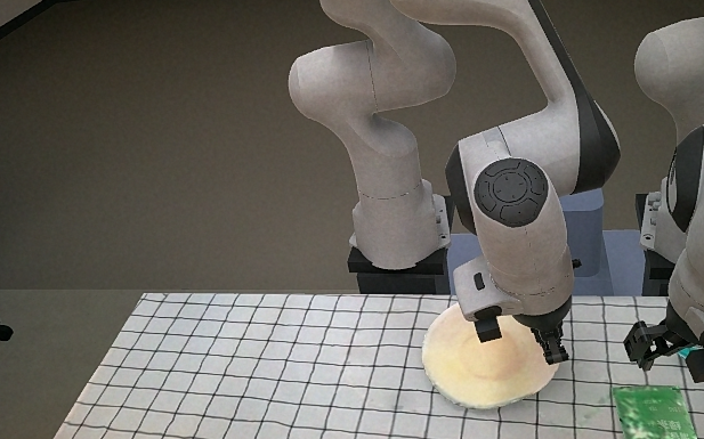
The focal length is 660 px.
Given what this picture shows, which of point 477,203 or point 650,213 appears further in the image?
point 650,213

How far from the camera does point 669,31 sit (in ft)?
2.798

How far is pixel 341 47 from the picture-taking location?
38.70 inches

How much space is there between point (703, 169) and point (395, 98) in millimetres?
468

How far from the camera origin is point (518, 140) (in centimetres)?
68.9

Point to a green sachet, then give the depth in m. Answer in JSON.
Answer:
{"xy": [666, 423], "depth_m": 0.844}

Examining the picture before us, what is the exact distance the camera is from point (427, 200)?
114.1cm

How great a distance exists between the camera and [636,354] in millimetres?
765

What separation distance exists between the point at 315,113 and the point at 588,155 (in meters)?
0.450

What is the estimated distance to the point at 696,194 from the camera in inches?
24.26

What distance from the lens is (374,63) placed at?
0.958 metres

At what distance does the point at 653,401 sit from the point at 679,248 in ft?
0.901

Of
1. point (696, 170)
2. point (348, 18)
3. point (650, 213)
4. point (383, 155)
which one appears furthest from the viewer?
point (650, 213)

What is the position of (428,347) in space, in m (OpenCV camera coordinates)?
(0.116, 0.192, 1.001)

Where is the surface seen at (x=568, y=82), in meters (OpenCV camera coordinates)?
(0.224, -0.141, 0.678)

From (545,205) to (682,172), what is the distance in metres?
0.147

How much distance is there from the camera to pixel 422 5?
2.194 feet

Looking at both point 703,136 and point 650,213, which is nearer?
point 703,136
